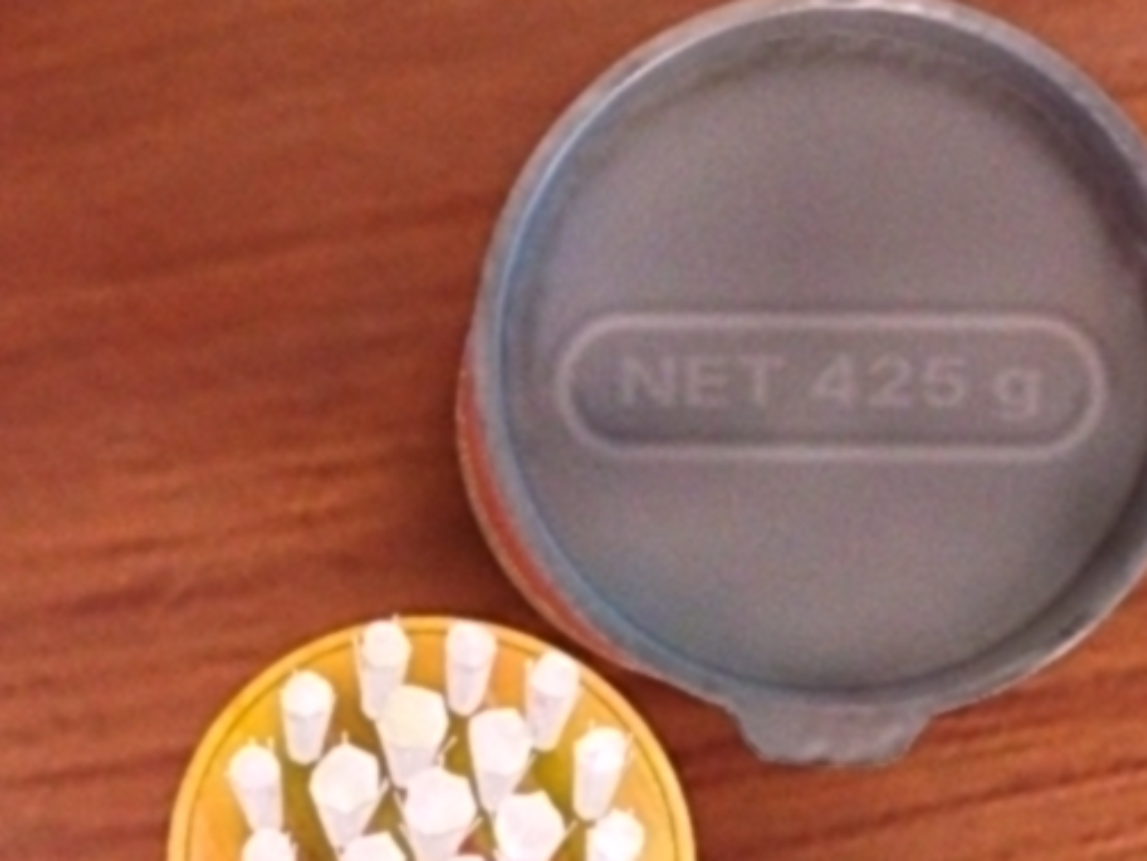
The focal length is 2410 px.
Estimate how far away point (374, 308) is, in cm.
29.4
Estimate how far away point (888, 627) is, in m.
0.221
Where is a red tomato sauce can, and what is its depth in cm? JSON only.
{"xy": [834, 522], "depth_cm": 22.1}
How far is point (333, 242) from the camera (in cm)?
29.4
